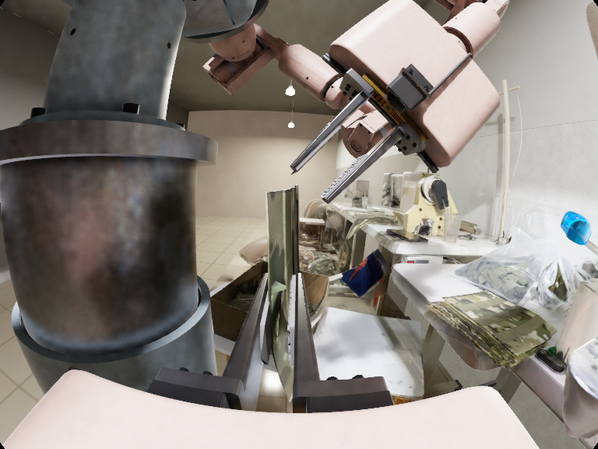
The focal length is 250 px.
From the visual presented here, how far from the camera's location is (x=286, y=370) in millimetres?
138

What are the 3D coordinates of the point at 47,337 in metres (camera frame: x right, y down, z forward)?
(-0.142, 0.063, 0.083)

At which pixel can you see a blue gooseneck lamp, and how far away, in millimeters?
(571, 221), 107 millimeters

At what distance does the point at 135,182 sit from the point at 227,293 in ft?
2.150

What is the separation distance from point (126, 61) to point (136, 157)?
0.220 feet

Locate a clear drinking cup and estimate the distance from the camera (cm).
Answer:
(453, 224), 72.6 cm

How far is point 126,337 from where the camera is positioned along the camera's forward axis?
0.108 metres

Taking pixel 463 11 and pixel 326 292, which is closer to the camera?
pixel 463 11

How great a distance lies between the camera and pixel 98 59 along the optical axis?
0.300ft

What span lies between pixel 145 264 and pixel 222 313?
0.562 metres

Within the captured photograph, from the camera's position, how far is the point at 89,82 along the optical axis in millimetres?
93

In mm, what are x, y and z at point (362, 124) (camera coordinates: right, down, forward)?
(95, -149, 352)

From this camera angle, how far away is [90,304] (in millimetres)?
94

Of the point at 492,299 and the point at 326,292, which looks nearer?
the point at 492,299

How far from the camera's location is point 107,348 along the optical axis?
10.0cm

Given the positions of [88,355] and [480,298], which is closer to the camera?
[88,355]

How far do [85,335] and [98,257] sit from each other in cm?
4.6

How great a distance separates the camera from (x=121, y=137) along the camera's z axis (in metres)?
0.084

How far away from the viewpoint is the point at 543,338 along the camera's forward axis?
231 millimetres
